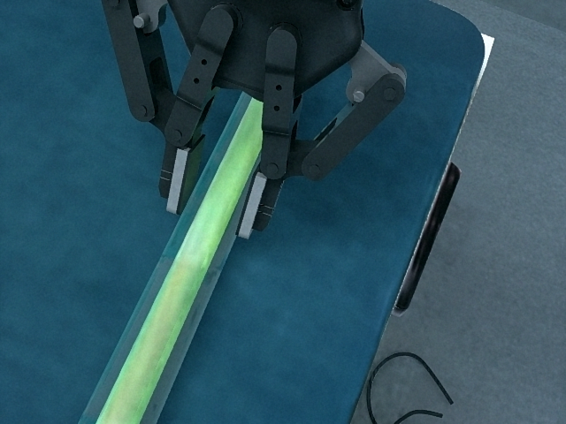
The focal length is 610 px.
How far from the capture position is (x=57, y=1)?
41.2 centimetres

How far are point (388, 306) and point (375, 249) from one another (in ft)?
0.114

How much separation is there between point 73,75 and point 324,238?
0.187 meters

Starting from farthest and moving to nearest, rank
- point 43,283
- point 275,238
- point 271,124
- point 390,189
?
point 390,189 > point 275,238 > point 43,283 > point 271,124

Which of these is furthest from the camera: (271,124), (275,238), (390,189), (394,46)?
(394,46)

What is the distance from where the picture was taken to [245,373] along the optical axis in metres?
0.301

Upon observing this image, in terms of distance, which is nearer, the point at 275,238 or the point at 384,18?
the point at 275,238

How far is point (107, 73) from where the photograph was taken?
0.386 meters

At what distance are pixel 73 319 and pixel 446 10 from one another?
0.348 metres

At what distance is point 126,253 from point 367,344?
136mm

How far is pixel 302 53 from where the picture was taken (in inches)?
9.76

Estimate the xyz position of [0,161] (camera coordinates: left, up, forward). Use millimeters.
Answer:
(158, 29, 342)

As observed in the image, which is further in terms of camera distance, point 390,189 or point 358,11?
point 390,189

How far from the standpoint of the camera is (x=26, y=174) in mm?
340

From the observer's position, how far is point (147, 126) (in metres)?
0.369

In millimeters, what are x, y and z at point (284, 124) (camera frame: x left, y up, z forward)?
(-1, 37, 258)

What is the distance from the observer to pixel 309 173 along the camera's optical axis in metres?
0.272

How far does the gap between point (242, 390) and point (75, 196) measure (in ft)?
0.463

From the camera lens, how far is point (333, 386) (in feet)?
0.995

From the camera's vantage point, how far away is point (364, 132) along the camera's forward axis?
258mm

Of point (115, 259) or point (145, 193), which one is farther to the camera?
point (145, 193)

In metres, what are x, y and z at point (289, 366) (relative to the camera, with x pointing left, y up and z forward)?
(-0.003, -0.077, 0.306)

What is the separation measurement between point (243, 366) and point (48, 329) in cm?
9.7
